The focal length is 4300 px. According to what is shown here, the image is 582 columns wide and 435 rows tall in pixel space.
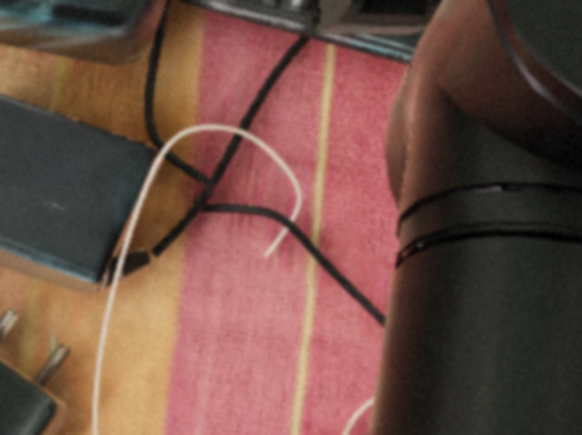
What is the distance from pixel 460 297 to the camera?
946 millimetres

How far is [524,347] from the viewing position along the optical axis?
36.80 inches

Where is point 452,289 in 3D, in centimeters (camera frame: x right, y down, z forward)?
(3.6, 1.6, 94.8)

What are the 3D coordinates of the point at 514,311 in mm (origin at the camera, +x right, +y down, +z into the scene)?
(49, 21, 938)

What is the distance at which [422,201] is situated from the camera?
96.8 centimetres

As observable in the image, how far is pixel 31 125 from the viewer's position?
4.304 feet

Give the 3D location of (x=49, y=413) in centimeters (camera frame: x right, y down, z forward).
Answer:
(-7.4, 6.0, 131.8)

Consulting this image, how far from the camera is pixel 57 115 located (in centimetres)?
131.3

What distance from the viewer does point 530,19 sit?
3.028 feet

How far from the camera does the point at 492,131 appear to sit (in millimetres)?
958

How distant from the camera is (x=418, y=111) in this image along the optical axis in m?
0.98

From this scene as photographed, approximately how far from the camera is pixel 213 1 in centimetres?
135.2
